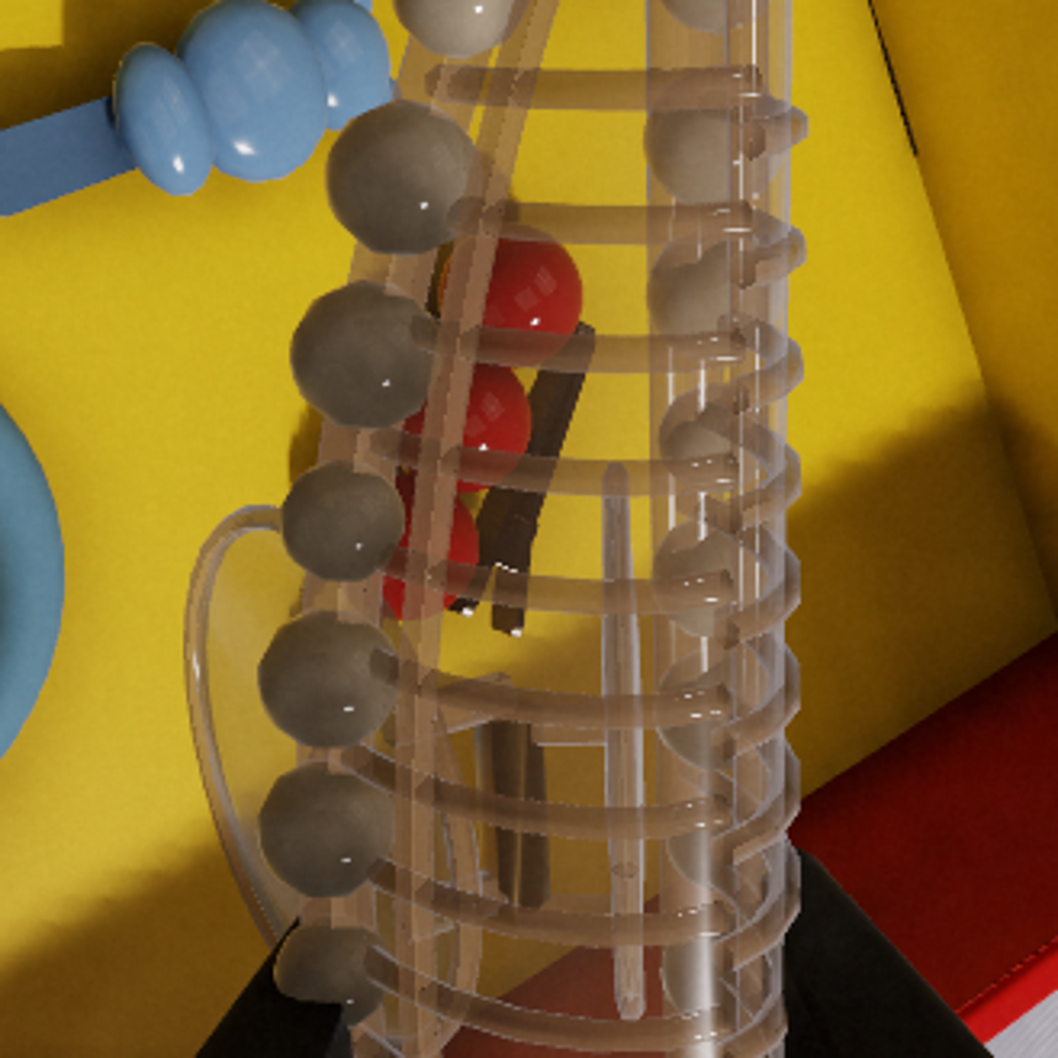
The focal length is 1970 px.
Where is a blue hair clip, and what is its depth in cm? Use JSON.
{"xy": [226, 110], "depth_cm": 22.4}
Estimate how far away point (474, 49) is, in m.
0.080
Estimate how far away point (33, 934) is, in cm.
23.6
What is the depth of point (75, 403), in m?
0.232
